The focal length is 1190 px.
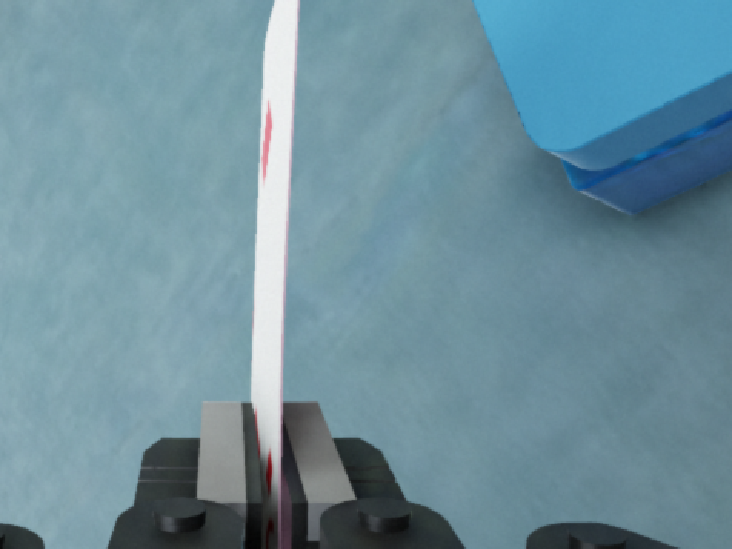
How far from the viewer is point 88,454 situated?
0.38 meters

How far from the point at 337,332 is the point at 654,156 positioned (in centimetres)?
11.0

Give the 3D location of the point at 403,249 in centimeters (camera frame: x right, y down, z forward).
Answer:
(1.0, -0.7, 32.9)

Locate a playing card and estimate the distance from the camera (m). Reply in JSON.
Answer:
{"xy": [274, 269], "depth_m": 0.141}

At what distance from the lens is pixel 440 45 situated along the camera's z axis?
0.33 m

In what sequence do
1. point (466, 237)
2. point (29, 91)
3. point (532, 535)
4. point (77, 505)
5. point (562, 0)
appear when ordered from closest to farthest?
point (532, 535)
point (562, 0)
point (466, 237)
point (77, 505)
point (29, 91)

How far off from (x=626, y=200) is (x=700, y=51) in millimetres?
55

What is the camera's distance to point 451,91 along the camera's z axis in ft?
1.07

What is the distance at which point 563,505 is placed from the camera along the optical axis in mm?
300

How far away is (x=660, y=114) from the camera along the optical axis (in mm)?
242

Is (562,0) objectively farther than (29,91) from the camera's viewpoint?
No

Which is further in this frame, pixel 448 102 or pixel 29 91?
pixel 29 91

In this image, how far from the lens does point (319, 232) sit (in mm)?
343

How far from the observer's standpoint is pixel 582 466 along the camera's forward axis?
0.30 metres

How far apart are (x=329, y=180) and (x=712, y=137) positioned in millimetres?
116

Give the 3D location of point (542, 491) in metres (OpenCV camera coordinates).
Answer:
(0.042, 0.053, 0.303)

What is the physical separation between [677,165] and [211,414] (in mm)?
157

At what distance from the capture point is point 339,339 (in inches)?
13.21
